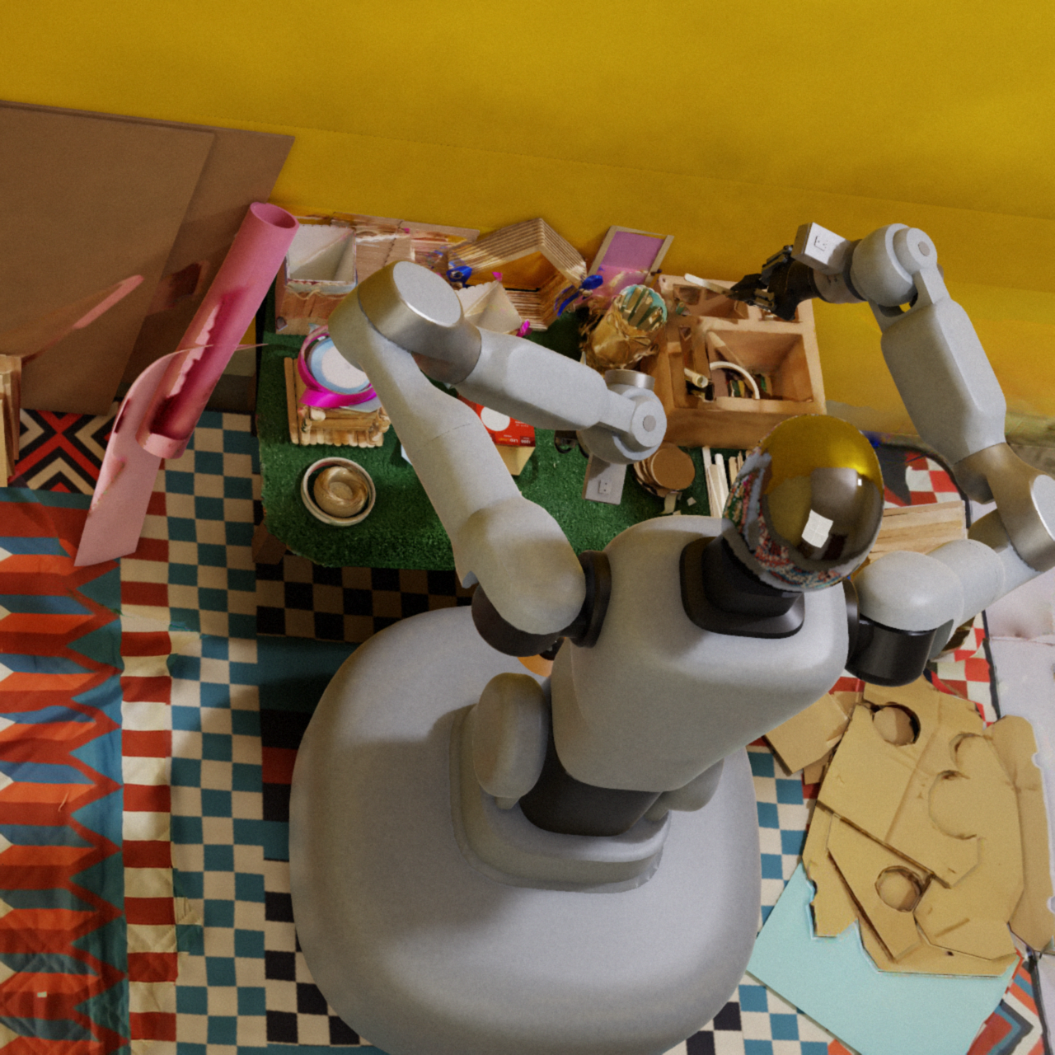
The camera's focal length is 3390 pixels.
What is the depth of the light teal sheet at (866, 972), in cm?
450.6
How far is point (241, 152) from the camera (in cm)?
401.6
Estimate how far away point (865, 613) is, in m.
3.632
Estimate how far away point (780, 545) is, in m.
3.321
